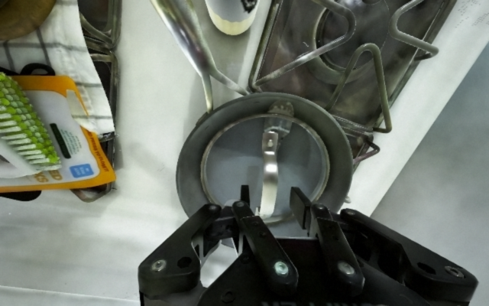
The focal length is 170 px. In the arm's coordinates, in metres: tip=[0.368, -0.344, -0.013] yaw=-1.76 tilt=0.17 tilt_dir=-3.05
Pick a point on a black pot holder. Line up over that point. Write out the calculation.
Black pot holder: pixel (25, 72)
Spot straight below the gripper: (266, 189)
Offset right in the image ≈ -0.253 m
Offset up in the image ≈ 0.102 m
Image right, in the arm's axes = (cos(yaw), sin(yaw)) = (cos(-1.76), sin(-1.76)) = (-0.188, -0.982)
Image up, in the arm's axes = (-sin(yaw), cos(yaw)) = (0.982, -0.188)
Move = offset right · image right + offset up · image up = -0.253 · (-0.188, -0.982) + 0.102 · (0.982, -0.188) = (0.148, 0.229) m
Goal = tip + move = (0.368, -0.344) + (0.148, 0.229) = (0.516, -0.115) m
Length of the move = √(0.148² + 0.229²) = 0.273 m
Lined up before moving (within 0.02 m)? 0.273 ≥ 0.02, so no
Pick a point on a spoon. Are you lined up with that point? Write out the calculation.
Spoon: pixel (283, 109)
Spot straight below the gripper: (266, 189)
Offset right in the image ≈ 0.018 m
Offset up in the image ≈ 0.079 m
Image right, in the arm's axes = (cos(yaw), sin(yaw)) = (cos(-1.76), sin(-1.76)) = (-0.188, -0.982)
Image up, in the arm's axes = (-sin(yaw), cos(yaw)) = (0.982, -0.188)
Move = offset right · image right + offset up · image up = 0.018 · (-0.188, -0.982) + 0.079 · (0.982, -0.188) = (0.074, -0.033) m
Goal = tip + move = (0.368, -0.344) + (0.074, -0.033) = (0.442, -0.377) m
Length of the move = √(0.074² + (-0.033)²) = 0.081 m
Lined up (within 0.02 m)? 0.081 ≥ 0.02, so no
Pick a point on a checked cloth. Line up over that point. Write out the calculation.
Checked cloth: pixel (59, 45)
Spot straight below the gripper: (266, 189)
Offset right in the image ≈ -0.213 m
Offset up in the image ≈ 0.129 m
Image right, in the arm's axes = (cos(yaw), sin(yaw)) = (cos(-1.76), sin(-1.76)) = (-0.188, -0.982)
Image up, in the arm's axes = (-sin(yaw), cos(yaw)) = (0.982, -0.188)
Move = offset right · image right + offset up · image up = -0.213 · (-0.188, -0.982) + 0.129 · (0.982, -0.188) = (0.167, 0.185) m
Goal = tip + move = (0.368, -0.344) + (0.167, 0.185) = (0.535, -0.159) m
Length of the move = √(0.167² + 0.185²) = 0.249 m
Lined up before moving (within 0.02 m)? 0.249 ≥ 0.02, so no
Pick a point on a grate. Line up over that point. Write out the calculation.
Grate: pixel (418, 43)
Spot straight below the gripper: (266, 189)
Offset right in the image ≈ 0.177 m
Offset up in the image ≈ 0.157 m
Image right, in the arm's axes = (cos(yaw), sin(yaw)) = (cos(-1.76), sin(-1.76)) = (-0.188, -0.982)
Image up, in the arm's axes = (-sin(yaw), cos(yaw)) = (0.982, -0.188)
Move = offset right · image right + offset up · image up = 0.177 · (-0.188, -0.982) + 0.157 · (0.982, -0.188) = (0.121, -0.203) m
Goal = tip + move = (0.368, -0.344) + (0.121, -0.203) = (0.489, -0.547) m
Length of the move = √(0.121² + (-0.203)²) = 0.236 m
Lined up before moving (within 0.02 m)? 0.236 ≥ 0.02, so no
